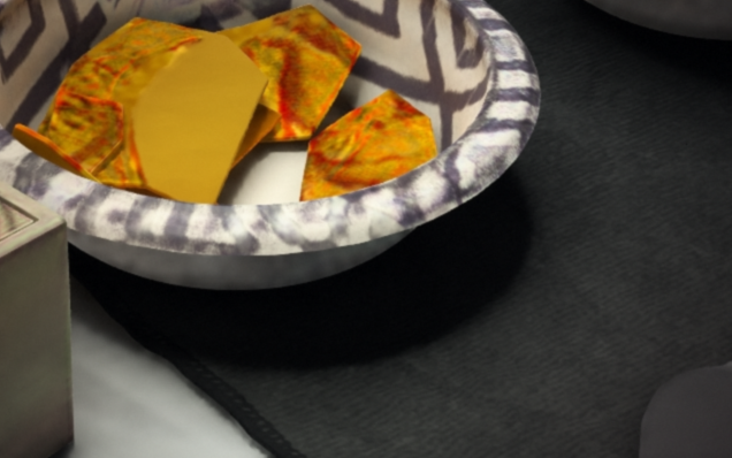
For this image, determine the depth of the spot at column 723, row 313. In centimeters, please.
The camera is 58.8cm from the spot at column 723, row 313.
The spot at column 656, row 300 to the spot at column 358, row 363, how far, in centimeters?
7.9cm or so.
Does the gap between the lens and the spot at column 358, row 363 exceed 20cm?
Yep
The spot at column 387, row 389 to the spot at column 555, row 272, how far, in centimeters?
6.5cm or so.
